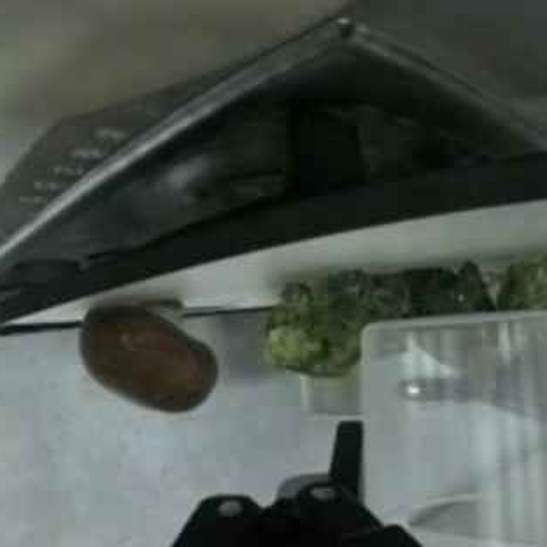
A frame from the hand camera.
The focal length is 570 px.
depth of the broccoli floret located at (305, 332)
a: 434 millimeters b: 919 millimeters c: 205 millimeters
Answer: c
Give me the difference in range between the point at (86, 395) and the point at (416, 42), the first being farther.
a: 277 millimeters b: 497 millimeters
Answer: b
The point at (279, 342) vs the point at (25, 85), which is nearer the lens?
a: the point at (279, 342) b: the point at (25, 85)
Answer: b
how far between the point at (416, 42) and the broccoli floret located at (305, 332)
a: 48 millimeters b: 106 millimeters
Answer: b
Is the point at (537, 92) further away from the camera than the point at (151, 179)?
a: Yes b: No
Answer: b
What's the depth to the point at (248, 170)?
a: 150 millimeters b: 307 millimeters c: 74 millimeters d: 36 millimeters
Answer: b
